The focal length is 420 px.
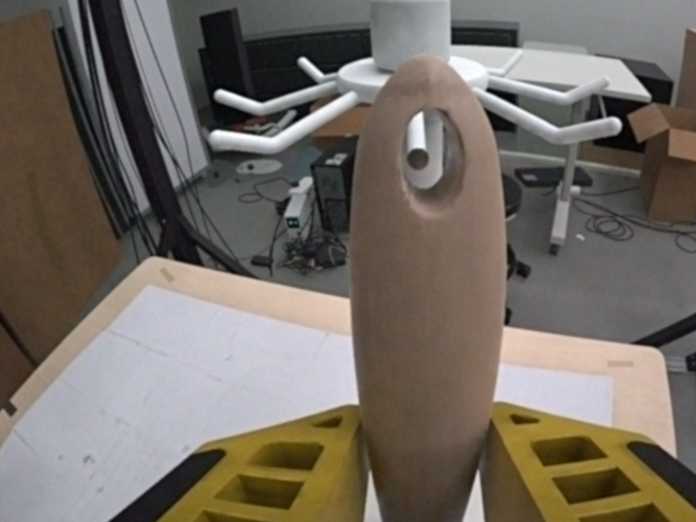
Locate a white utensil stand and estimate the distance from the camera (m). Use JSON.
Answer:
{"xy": [398, 16], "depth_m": 0.087}

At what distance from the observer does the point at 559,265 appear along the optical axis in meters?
1.603

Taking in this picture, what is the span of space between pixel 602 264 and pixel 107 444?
1.793 m

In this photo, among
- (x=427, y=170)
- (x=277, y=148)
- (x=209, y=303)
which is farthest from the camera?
(x=209, y=303)

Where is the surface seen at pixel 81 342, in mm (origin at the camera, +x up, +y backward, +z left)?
(-155, -670, 500)

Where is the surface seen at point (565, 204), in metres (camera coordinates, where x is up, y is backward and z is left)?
(0.259, -1.749, -1.002)

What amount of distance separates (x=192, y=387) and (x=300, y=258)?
4.423 ft

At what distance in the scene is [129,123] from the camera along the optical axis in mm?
1359

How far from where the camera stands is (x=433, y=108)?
50 millimetres

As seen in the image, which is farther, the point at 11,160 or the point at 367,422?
the point at 11,160

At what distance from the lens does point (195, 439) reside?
48.2 cm

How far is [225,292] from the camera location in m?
0.745

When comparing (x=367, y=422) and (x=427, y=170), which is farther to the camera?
(x=427, y=170)

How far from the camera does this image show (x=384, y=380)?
0.064m

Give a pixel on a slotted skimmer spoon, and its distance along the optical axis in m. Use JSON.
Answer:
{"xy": [410, 397], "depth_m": 0.063}

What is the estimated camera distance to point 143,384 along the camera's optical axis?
56.0 centimetres

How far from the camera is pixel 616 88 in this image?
1.196m

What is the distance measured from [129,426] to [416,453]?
1.871ft

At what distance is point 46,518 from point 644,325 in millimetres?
1737
